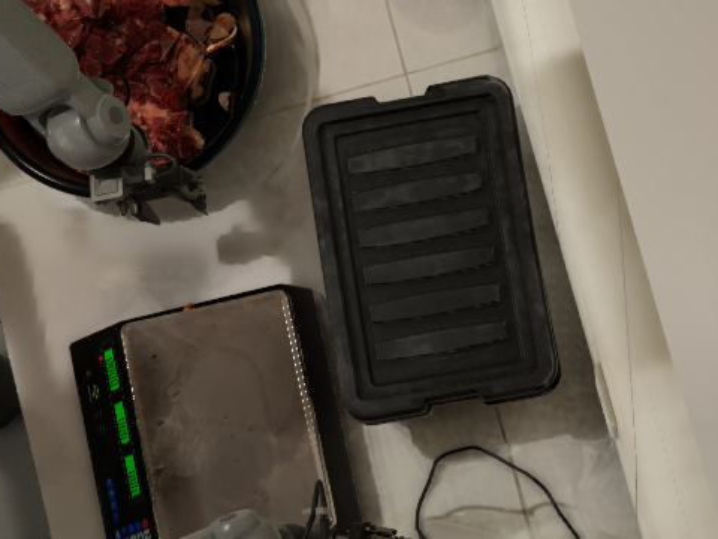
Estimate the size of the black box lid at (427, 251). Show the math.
Actual size ~ 39.7 cm
Edges: (402, 98), (452, 399)
Apparent size = sqrt((452 - 402)**2 + (399 - 98)**2) = 305 px
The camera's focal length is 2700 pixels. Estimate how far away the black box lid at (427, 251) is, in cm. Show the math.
Depth = focal length * actual size / apparent size = 2700 * 39.7 / 305 = 351.4 cm
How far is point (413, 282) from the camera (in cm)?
343.1
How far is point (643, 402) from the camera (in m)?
2.291
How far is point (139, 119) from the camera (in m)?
3.640
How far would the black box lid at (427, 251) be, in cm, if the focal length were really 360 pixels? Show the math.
Depth = focal length * actual size / apparent size = 360 * 39.7 / 305 = 46.9 cm
